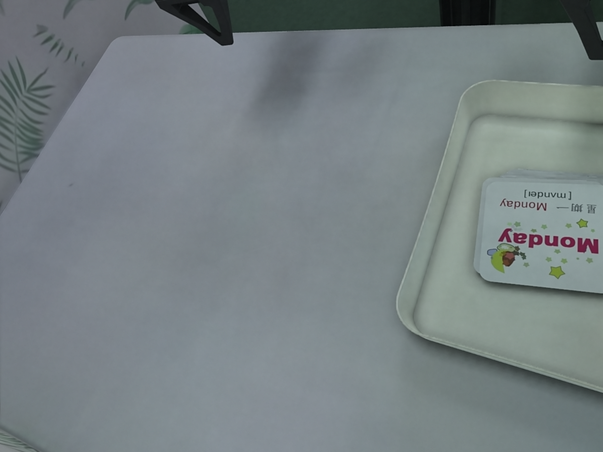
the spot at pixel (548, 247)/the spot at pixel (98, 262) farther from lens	The spot at pixel (98, 262)
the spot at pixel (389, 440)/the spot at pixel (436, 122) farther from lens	The spot at pixel (436, 122)
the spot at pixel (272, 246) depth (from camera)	19.5 inches
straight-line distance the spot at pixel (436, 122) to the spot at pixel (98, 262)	16.9 inches
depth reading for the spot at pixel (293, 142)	21.9 inches
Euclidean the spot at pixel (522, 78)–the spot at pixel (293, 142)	10.2 inches
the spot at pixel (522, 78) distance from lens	19.5 inches
